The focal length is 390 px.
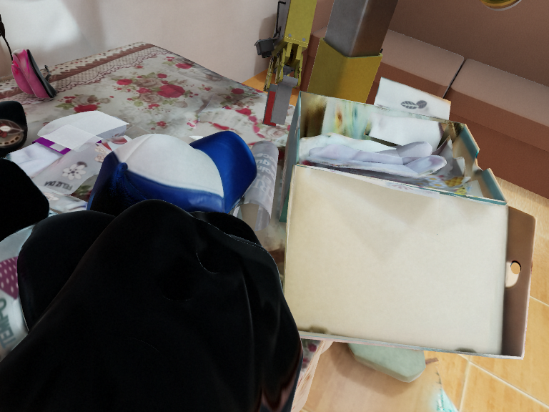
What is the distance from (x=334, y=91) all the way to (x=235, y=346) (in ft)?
2.952

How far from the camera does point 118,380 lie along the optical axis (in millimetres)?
323

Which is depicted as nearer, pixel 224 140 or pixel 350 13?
pixel 224 140

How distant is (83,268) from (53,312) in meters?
0.051

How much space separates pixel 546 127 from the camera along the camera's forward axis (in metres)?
1.925

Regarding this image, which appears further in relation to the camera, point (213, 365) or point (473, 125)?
point (473, 125)

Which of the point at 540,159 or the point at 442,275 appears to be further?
the point at 540,159

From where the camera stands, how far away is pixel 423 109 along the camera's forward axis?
0.768 metres

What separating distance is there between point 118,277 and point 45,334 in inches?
3.11

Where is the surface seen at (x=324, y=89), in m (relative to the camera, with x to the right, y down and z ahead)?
(0.150, -0.347, 1.155)

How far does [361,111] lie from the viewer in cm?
77.1

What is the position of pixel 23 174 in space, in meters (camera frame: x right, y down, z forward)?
(-0.344, -0.044, 0.531)

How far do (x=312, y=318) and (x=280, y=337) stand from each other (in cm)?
10.1

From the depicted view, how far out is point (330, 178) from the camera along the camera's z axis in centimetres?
58.0

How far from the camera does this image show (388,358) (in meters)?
1.217

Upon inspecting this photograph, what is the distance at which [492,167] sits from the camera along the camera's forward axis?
2.188 metres

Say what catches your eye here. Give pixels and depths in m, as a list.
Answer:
- white package (79,132): 0.666 m
- white daisy sock (416,169): 0.706 m

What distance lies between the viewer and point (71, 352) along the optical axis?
0.333 meters
